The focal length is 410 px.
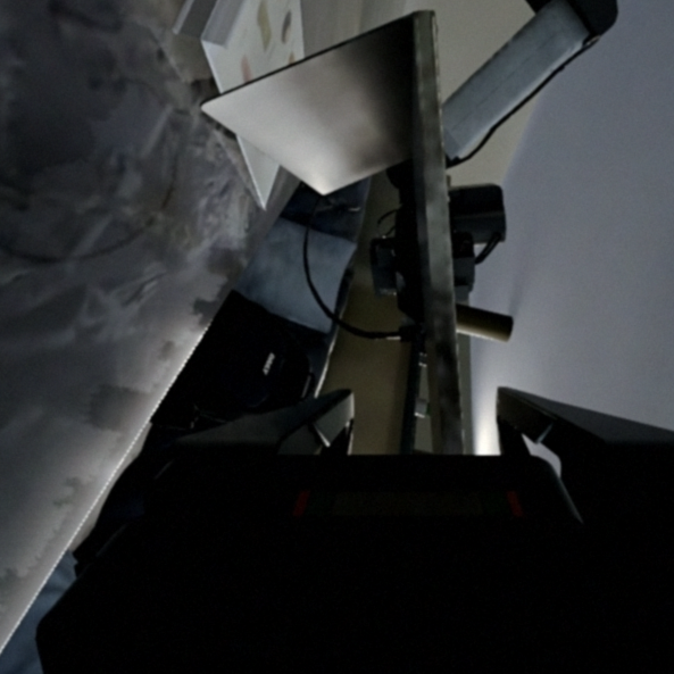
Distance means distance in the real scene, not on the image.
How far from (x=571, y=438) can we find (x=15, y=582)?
1.207 feet

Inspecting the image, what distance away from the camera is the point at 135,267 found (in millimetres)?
336

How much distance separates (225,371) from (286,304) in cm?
38.5

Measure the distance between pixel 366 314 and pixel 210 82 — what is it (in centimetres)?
146.1

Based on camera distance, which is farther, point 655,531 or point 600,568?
point 655,531

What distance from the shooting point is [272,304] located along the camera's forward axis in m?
1.432

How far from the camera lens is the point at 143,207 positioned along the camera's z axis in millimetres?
319

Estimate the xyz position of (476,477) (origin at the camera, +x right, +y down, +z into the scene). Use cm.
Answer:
(2.4, 2.2, 6.9)

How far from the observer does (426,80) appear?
135 millimetres

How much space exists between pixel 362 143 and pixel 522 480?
245 mm

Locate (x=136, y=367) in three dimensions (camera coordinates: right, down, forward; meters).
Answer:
(-0.157, 0.016, 0.390)

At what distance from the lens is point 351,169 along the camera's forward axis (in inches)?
12.35

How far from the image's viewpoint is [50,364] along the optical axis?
28.7 centimetres

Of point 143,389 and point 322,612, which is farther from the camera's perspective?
point 143,389

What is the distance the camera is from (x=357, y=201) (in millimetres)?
1513

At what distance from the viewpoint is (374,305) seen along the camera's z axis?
1.803 metres

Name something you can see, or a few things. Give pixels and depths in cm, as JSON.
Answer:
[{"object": "menu stand", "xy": [362, 97], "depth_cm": 18.7}]

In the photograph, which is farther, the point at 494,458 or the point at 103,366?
the point at 103,366
